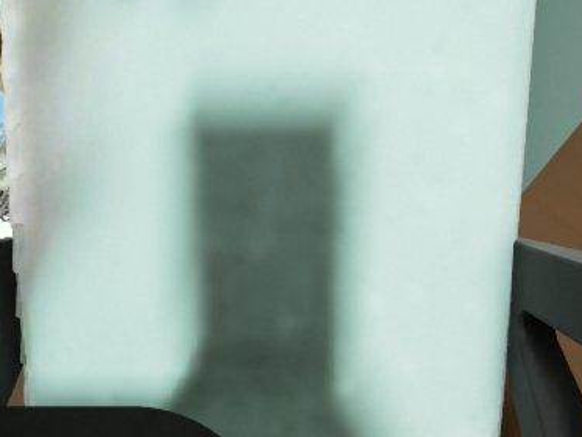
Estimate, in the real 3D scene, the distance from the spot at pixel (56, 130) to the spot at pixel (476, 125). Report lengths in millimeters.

~63mm

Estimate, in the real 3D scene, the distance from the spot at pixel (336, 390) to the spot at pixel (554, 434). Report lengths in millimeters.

~35mm

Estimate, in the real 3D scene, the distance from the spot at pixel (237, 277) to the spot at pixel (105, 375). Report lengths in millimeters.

~27mm

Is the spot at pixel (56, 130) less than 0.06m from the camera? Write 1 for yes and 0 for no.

0

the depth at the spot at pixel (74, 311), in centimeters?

~11.0cm

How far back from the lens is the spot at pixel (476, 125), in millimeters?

~99mm

